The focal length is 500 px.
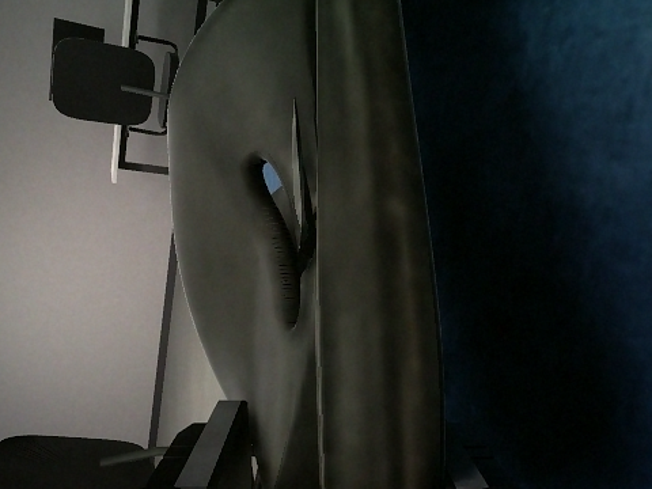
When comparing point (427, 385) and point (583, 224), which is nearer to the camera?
point (427, 385)

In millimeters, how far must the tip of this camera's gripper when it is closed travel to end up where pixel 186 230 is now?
64

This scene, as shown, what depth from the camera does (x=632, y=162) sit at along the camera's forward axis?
11.9cm

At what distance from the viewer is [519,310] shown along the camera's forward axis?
146 millimetres

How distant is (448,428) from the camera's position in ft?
0.312

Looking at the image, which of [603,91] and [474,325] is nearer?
[603,91]

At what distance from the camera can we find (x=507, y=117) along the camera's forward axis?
0.156 meters

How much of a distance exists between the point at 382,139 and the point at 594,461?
0.095 m

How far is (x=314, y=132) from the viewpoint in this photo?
0.097m

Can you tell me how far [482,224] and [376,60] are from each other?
80 mm

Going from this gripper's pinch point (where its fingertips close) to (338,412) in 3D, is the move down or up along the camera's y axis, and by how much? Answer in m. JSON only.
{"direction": "up", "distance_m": 0.019}

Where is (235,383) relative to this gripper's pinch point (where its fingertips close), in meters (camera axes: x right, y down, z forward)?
(-0.021, -0.013, 0.007)

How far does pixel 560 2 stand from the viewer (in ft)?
0.463

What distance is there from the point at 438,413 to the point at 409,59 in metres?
0.169

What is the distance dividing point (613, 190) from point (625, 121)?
0.055 ft

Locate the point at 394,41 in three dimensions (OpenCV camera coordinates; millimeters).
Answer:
(14, -43, 104)

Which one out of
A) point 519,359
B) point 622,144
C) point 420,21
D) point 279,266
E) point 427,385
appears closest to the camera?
point 427,385

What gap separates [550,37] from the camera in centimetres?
14.3

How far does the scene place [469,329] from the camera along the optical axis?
164 millimetres

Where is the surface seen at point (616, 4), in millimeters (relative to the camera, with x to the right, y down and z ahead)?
(73, -60, 126)

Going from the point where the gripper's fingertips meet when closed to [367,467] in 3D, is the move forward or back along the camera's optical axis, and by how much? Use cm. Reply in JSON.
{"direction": "back", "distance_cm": 3.2}

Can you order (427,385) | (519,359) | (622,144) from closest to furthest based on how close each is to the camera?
(427,385)
(622,144)
(519,359)

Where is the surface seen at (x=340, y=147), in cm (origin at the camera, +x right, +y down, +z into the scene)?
(0.3, -1.8, 9.4)

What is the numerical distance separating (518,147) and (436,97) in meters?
0.049

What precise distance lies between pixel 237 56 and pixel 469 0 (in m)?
0.104

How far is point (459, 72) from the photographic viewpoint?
0.178m
